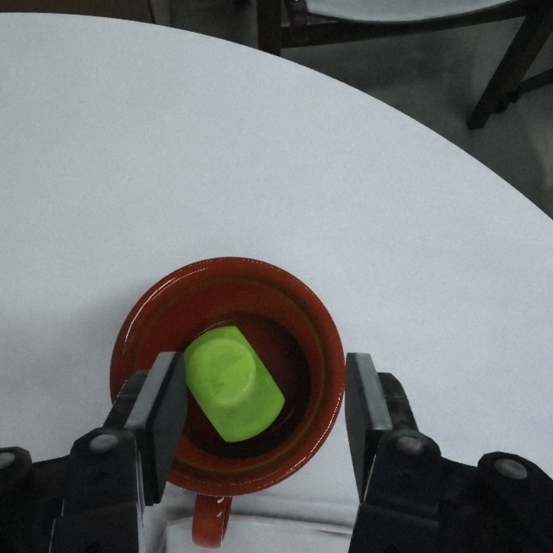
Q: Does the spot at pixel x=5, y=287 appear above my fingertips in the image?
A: yes
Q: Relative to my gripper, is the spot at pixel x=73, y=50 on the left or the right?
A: left
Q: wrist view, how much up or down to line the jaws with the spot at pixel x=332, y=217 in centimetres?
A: 1.3 cm up
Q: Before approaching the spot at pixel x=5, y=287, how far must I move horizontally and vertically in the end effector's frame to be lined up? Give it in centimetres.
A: 15.1 cm to the left, 2.1 cm down
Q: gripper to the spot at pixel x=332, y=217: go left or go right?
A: right
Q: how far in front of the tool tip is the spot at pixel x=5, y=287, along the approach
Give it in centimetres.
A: approximately 13.7 cm
